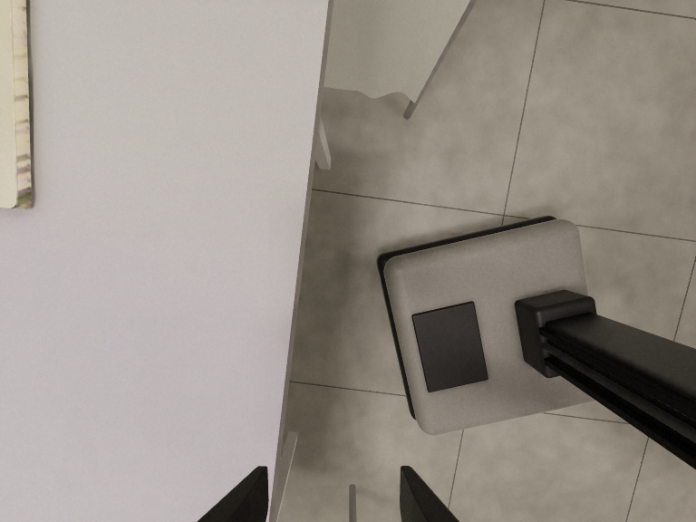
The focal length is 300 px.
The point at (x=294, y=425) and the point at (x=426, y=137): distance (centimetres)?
97.7 cm
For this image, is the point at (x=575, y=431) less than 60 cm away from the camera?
no
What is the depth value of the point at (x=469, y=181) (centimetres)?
87.0 cm
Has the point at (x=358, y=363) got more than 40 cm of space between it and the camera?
yes
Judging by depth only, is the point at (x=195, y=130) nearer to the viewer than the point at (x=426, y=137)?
yes
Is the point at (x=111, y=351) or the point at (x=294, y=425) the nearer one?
the point at (x=111, y=351)
